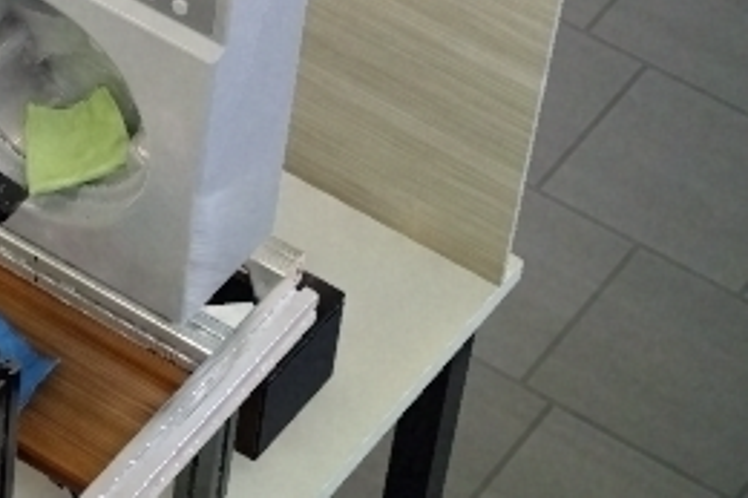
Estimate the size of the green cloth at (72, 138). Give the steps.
Physical span: about 9.7 cm
Edge pixels: (23, 150), (124, 126)
Apparent span = sqrt((124 - 23)^2 + (150 - 126)^2) = 104 px
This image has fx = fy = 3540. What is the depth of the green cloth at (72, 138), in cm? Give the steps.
Distance = focal length * physical span / apparent span = 3540 * 9.7 / 104 = 330.2 cm
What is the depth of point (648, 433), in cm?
440.6
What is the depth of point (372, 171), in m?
3.583
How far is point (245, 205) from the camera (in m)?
3.271
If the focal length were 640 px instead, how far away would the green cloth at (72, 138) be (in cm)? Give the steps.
Distance = focal length * physical span / apparent span = 640 * 9.7 / 104 = 59.7 cm
